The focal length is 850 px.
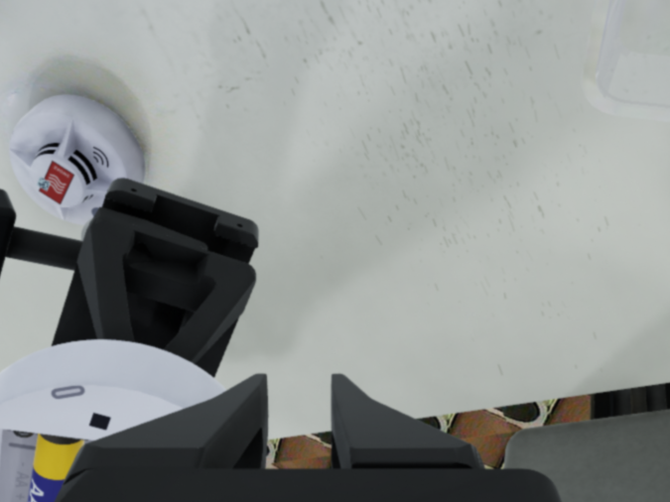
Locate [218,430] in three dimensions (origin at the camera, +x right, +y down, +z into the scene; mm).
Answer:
(-19, 29, 138)

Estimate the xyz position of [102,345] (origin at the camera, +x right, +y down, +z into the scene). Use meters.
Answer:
(-0.070, 0.028, 0.256)

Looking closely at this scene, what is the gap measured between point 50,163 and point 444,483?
524 mm

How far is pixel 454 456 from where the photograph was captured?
123mm

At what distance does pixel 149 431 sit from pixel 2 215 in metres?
0.24

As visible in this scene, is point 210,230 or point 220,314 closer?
point 220,314

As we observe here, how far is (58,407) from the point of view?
0.790 feet

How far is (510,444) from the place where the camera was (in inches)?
27.02

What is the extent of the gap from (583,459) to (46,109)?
0.46 metres

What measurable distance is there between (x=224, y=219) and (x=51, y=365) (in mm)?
120

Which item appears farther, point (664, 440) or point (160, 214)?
point (664, 440)

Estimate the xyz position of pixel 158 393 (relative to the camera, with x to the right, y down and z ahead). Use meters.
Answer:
(-0.050, 0.040, 0.242)

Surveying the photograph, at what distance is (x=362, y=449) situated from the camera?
0.409 feet

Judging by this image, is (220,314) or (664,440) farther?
(664,440)

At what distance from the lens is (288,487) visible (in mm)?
118

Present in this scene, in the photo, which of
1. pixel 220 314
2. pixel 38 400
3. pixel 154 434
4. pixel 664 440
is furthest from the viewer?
pixel 664 440

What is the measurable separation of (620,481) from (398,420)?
1.696 ft

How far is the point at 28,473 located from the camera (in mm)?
269

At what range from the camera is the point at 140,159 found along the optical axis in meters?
0.61

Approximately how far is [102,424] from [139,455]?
0.13m

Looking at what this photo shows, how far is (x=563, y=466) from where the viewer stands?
0.64 meters

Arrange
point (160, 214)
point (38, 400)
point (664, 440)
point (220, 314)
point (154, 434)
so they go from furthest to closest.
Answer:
point (664, 440) > point (160, 214) > point (220, 314) > point (38, 400) > point (154, 434)

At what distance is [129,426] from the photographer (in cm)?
24.5
